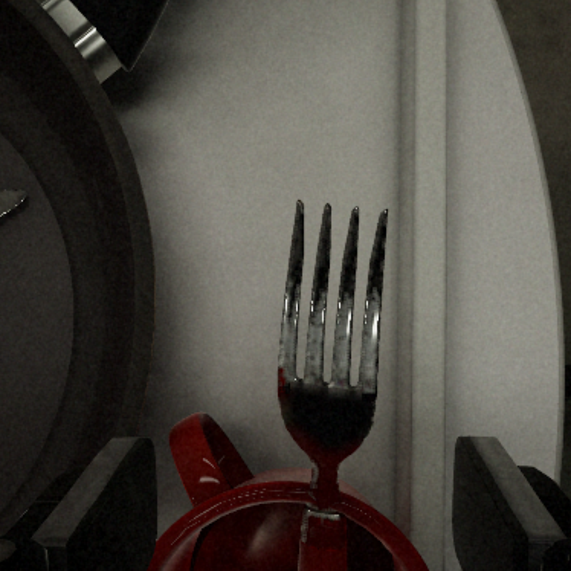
The gripper's remaining advance to be level with the fork at (341, 408) is 1.7 inches.
In the end effector's frame, the spot at pixel (287, 341)'s up/down displacement from the approach line is 0.7 inches up.
Laterally, the fork at (341, 408) lies away from the gripper tips by 0.3 inches right.
